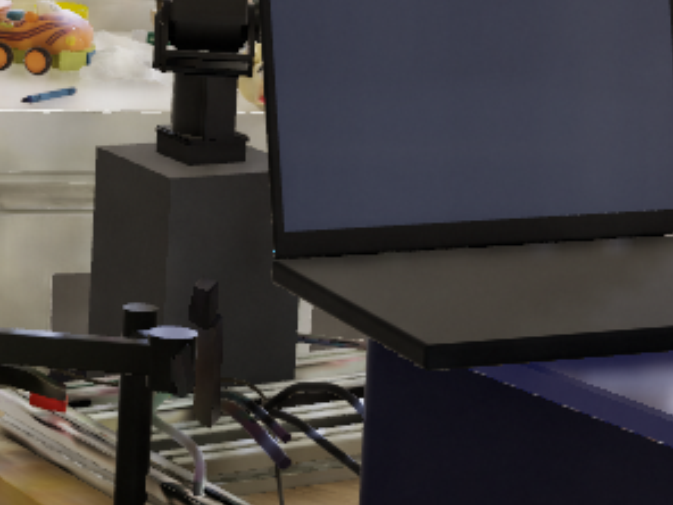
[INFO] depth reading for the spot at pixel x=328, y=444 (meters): 2.5
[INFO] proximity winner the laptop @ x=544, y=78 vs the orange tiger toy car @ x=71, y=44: laptop
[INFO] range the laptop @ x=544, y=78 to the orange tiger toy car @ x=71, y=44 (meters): 0.8
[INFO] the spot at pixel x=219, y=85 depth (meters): 2.8
